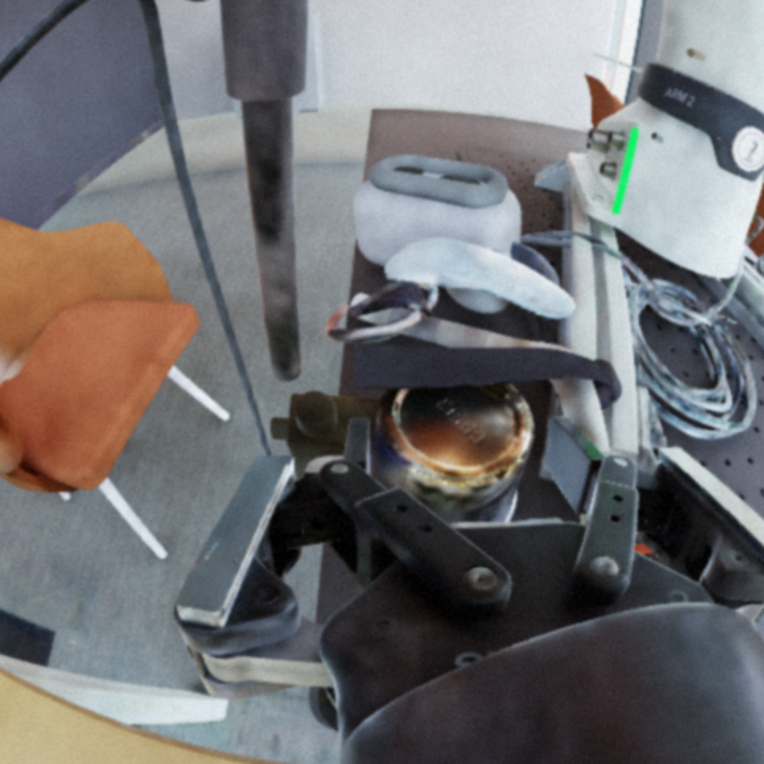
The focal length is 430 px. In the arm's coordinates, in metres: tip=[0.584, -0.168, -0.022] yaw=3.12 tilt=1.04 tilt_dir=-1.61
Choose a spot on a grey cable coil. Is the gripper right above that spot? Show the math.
Grey cable coil: at (642, 295)
Going straight down, the gripper lands at: (438, 495)
Gap right in the picture ≈ 0.168 m
Gap up in the picture ≈ 0.138 m
Picture right, in the arm's axes = (cos(yaw), sin(yaw)) = (cos(3.12), sin(3.12)) = (-1.000, 0.022)
Picture up, in the arm's axes = (-sin(yaw), cos(yaw)) = (-0.022, -1.000)
Move = gap right × picture right + gap up × picture up = 0.168 × (-1.000, 0.022) + 0.138 × (-0.022, -1.000) = (-0.171, -0.134) m
Goal = tip + move = (0.584, -0.168) + (-0.171, -0.134) = (0.413, -0.302) m
Distance to move = √((-0.171)² + (-0.134)²) = 0.217 m
Lined up (within 0.02 m)? 0.217 ≥ 0.02, so no
